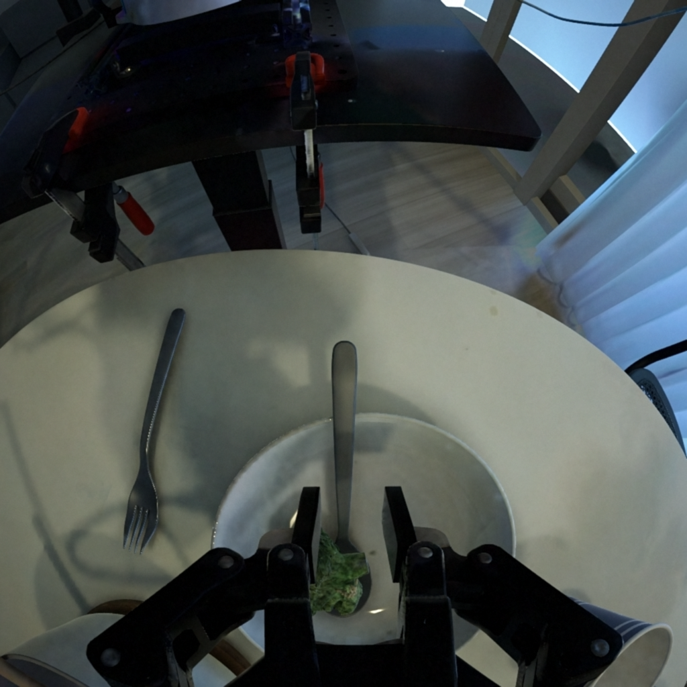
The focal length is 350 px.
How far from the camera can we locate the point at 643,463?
23.2cm

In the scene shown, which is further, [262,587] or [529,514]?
[529,514]

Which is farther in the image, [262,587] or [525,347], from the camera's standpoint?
[525,347]

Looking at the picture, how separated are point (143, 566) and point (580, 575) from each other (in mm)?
365

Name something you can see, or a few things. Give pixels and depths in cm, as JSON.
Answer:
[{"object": "fork", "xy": [141, 492], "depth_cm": 21.8}, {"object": "silver utensil", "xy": [345, 425], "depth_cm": 18.4}]

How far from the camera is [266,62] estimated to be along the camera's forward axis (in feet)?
0.717

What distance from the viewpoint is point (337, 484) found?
0.186 metres

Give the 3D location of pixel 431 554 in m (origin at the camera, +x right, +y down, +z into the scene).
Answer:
(0.027, 0.065, 0.092)

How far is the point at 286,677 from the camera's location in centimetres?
4.8

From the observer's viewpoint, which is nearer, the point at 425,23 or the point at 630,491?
the point at 630,491

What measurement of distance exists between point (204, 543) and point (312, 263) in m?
0.231

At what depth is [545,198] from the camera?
1194 millimetres

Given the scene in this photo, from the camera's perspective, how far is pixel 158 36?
8.20 inches

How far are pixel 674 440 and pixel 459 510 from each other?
26.9 centimetres

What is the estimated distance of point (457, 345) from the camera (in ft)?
0.843

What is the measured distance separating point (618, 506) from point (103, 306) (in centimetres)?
49.6

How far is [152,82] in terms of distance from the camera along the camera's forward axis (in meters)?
0.215

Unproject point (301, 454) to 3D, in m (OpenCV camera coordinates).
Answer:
(-0.026, 0.069, 0.209)
